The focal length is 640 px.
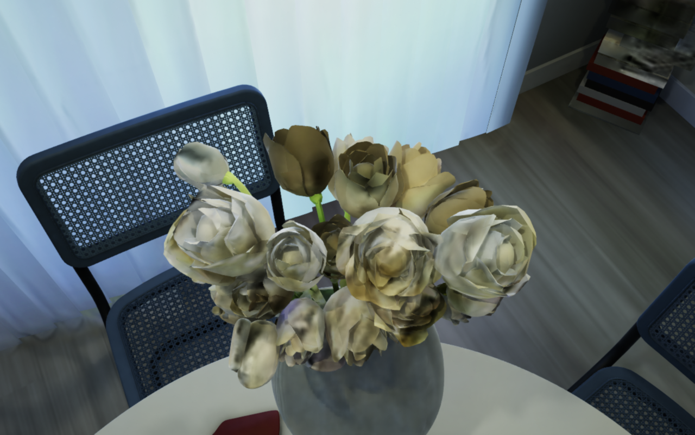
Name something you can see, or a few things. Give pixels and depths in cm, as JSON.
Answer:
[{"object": "chair", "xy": [266, 185], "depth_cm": 133.8}, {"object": "flowers", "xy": [458, 244], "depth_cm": 37.9}]

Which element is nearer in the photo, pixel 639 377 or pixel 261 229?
pixel 261 229

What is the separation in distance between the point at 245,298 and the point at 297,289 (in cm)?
5.3

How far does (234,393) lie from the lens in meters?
0.963

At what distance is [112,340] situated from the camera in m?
1.331

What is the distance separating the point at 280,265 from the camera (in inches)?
15.07

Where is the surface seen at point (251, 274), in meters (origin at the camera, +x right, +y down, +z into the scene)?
(-0.063, 0.037, 0.422)

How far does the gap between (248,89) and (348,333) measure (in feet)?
2.731

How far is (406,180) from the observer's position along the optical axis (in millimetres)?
445

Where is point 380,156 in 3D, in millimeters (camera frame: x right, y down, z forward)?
(22, -40, 428)

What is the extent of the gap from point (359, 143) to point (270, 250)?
9.7 cm

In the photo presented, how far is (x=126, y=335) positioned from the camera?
1344mm

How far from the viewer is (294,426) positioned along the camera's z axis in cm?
72.6

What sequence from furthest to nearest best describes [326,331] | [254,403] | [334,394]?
[254,403] → [334,394] → [326,331]

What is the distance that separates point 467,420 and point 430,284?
583 millimetres

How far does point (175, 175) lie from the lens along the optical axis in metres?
1.227

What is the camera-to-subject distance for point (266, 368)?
0.432m

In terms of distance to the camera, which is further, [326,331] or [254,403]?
[254,403]
